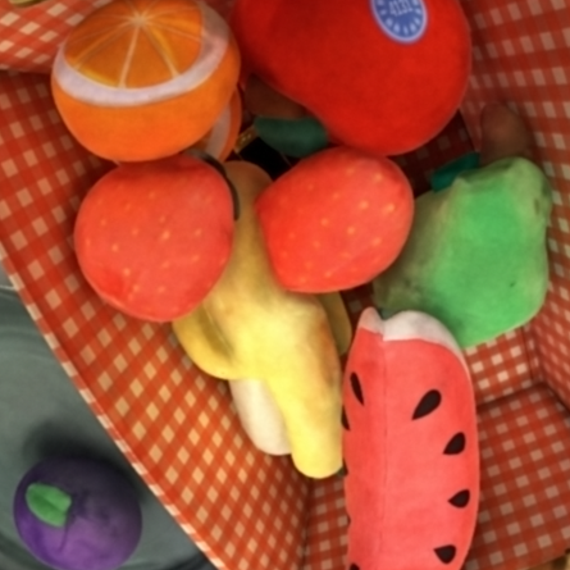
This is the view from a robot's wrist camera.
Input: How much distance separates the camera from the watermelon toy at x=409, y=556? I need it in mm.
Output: roughly 173 millimetres
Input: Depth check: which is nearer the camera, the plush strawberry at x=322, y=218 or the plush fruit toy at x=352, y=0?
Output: the plush fruit toy
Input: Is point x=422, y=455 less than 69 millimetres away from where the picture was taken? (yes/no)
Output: no
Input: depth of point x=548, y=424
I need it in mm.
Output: roughly 229 millimetres
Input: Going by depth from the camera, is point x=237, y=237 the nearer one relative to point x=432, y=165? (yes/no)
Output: yes
